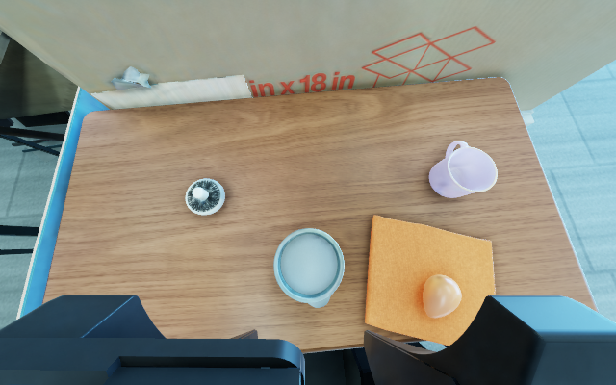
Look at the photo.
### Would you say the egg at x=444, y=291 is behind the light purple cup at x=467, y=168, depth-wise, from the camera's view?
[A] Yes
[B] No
[B] No

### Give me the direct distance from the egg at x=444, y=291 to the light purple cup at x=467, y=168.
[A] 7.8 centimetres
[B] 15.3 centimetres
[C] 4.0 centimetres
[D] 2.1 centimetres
[B] 15.3 centimetres

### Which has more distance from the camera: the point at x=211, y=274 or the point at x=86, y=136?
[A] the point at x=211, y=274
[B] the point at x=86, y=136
[B] the point at x=86, y=136

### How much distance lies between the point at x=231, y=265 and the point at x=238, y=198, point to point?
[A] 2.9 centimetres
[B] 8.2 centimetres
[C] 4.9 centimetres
[B] 8.2 centimetres

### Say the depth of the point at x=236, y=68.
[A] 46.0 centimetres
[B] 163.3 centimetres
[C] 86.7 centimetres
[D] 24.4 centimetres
[D] 24.4 centimetres

